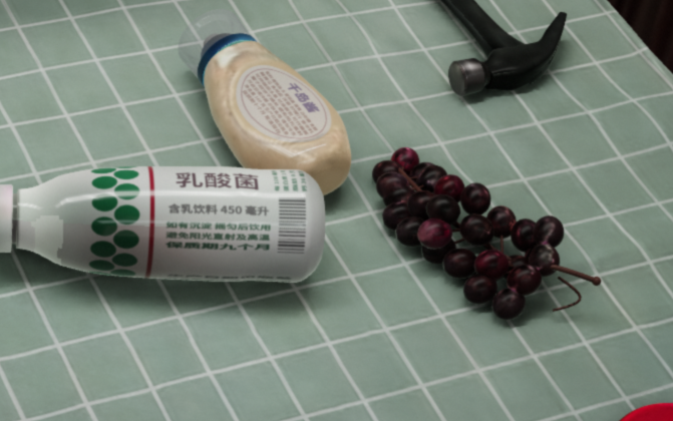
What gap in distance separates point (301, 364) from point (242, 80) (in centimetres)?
21.5

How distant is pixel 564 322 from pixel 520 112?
198 mm

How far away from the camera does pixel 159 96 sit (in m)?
1.360

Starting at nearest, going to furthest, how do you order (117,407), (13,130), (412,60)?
(117,407)
(13,130)
(412,60)

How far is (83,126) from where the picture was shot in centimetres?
132.5

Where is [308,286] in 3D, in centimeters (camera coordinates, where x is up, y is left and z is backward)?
(-4.7, 1.7, -125.0)

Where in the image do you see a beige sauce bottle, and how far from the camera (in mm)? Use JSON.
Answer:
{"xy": [263, 106], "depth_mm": 1301}

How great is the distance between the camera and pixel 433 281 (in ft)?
4.169

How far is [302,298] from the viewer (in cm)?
124.1

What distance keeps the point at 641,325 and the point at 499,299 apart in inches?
3.78

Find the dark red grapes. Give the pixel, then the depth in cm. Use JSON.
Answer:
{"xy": [421, 196], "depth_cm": 128.1}

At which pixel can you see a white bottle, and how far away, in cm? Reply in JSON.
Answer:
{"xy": [243, 214], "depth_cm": 119.8}

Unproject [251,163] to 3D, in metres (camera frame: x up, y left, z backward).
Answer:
(0.030, 0.054, -1.292)

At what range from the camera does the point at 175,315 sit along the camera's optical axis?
1.214 meters

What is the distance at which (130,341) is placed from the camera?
1.192 metres

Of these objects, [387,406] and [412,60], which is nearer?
[387,406]

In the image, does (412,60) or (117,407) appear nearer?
(117,407)

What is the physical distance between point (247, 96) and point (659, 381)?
319 mm

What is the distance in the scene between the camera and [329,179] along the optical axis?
129.2 centimetres

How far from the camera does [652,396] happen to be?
1229mm
